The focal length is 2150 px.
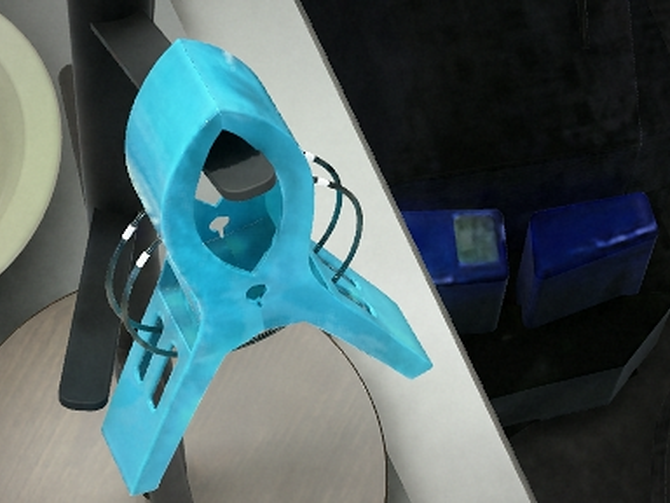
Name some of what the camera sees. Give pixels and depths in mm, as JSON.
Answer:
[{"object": "blue peg", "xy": [206, 93], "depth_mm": 421}]

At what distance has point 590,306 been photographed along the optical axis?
1574 millimetres

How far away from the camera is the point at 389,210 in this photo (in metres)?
0.887

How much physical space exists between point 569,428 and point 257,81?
47.93 inches

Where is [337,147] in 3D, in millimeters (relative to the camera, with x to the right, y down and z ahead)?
(1, -43, 898)

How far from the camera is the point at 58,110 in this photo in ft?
2.802

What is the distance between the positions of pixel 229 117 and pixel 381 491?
415mm

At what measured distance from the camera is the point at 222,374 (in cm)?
83.4

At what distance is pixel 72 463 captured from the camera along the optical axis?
818 millimetres

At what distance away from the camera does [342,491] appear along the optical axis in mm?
816

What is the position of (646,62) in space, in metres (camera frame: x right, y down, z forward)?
(0.219, -0.133, 1.513)

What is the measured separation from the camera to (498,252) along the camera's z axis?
1483 mm

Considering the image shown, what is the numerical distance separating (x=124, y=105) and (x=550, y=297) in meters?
1.029

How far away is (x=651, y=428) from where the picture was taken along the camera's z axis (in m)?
1.634

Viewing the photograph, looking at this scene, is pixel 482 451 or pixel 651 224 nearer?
pixel 482 451

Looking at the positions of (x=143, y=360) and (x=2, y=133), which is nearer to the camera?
(x=143, y=360)

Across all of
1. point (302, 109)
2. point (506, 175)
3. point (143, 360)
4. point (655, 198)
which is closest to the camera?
point (143, 360)

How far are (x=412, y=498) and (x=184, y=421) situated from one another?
36.1cm
